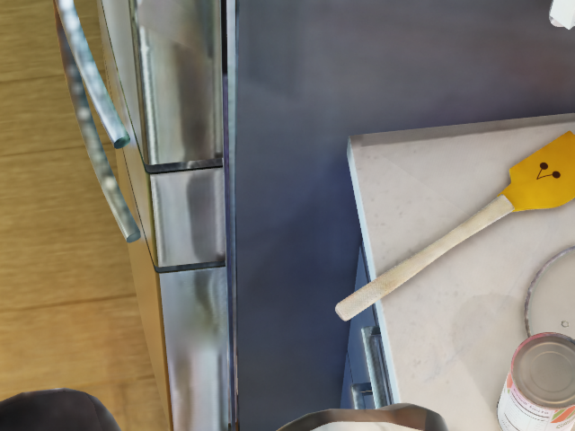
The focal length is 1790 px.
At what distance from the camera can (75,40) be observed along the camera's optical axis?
2019mm

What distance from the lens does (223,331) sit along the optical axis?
2.271 meters

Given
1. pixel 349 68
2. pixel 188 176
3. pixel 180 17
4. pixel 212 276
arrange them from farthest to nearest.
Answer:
pixel 212 276 > pixel 188 176 > pixel 349 68 > pixel 180 17

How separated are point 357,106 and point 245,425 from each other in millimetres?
873

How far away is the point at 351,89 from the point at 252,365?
686 millimetres

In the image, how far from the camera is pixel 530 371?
162.1 centimetres

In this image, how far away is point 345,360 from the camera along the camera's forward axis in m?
2.397

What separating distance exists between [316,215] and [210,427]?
0.654 m

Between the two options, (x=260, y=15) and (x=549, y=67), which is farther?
(x=549, y=67)

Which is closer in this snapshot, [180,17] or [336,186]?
[180,17]

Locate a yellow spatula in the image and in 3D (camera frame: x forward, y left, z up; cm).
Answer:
[540, 183], at (182.5, -25.8, 3.3)

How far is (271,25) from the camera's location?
5.433 feet

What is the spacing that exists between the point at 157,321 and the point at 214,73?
0.611 metres

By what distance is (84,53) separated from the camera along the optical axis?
2.011 metres

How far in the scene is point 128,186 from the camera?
7.297 feet

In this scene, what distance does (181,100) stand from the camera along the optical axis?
5.762ft

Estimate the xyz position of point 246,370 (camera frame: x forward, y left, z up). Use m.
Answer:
(2.384, 0.055, -0.207)

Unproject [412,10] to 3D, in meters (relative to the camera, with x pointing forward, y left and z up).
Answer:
(1.663, -0.117, 0.191)
